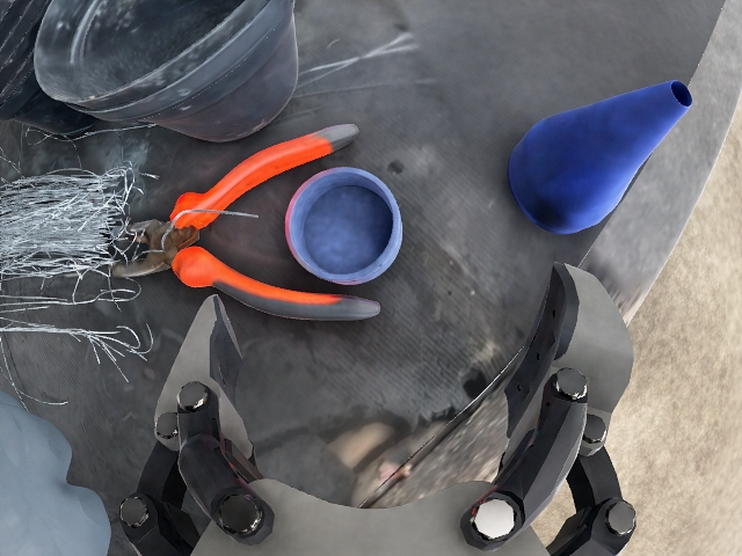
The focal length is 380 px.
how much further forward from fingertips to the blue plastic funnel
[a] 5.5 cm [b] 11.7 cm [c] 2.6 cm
a
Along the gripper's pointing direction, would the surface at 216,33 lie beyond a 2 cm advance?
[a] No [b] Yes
b
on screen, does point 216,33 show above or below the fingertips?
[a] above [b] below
a
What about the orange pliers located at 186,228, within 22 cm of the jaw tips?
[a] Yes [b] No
a
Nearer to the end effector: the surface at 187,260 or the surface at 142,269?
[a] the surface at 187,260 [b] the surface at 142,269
a
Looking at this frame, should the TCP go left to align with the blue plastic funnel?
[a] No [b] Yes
a
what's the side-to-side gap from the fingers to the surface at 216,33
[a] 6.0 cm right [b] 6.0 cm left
b
